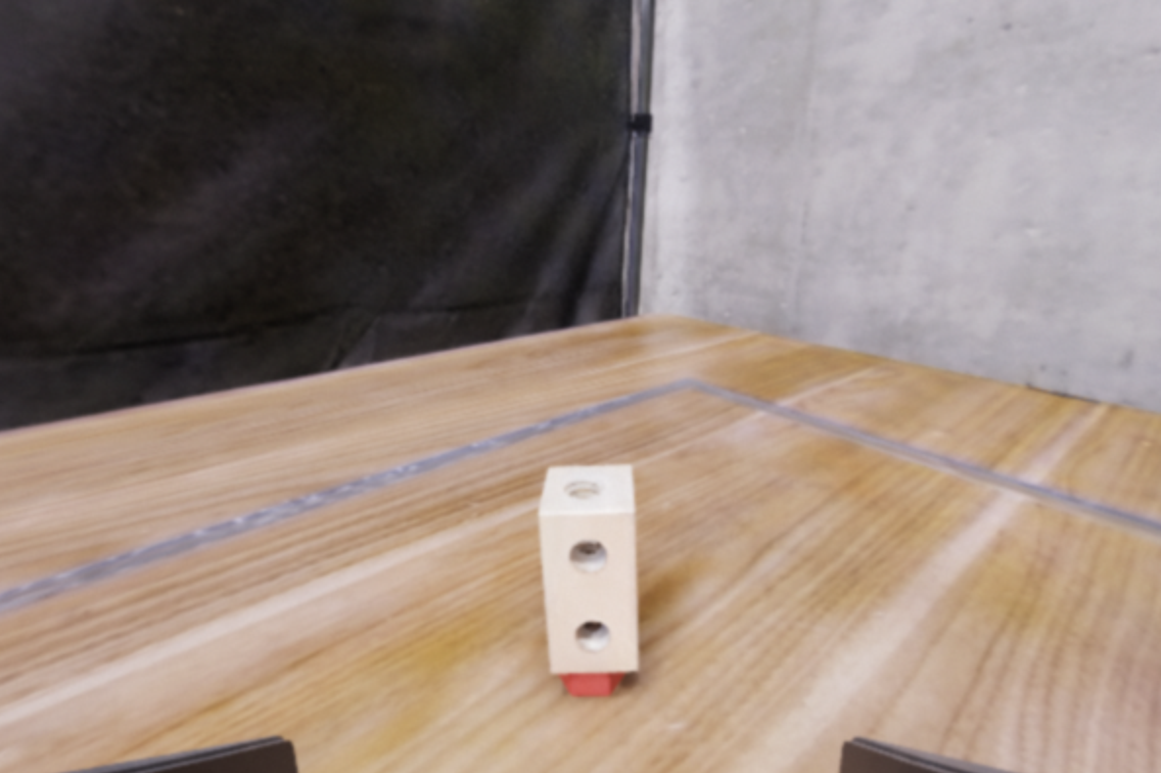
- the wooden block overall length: 6.7cm
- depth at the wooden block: 17.3cm
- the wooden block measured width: 2.9cm
